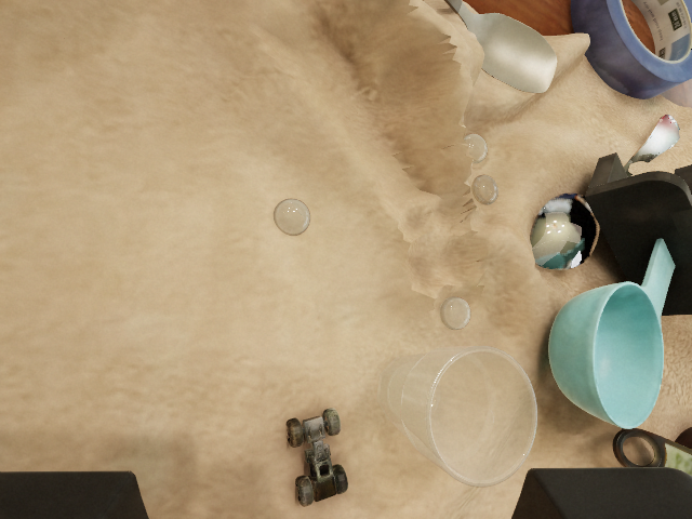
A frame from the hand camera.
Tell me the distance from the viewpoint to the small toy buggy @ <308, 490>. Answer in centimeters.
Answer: That's 17.6 centimeters.
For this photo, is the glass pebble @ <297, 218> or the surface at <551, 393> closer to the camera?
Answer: It looks like the glass pebble @ <297, 218> is nearer.
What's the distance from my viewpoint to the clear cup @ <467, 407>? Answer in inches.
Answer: 7.6 inches.
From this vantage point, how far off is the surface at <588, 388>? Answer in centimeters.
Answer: 18.5 centimeters, roughly.
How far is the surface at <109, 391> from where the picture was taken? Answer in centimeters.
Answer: Maybe 16.3 centimeters.
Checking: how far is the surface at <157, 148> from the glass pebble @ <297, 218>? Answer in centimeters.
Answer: My estimate is 6.8 centimeters.
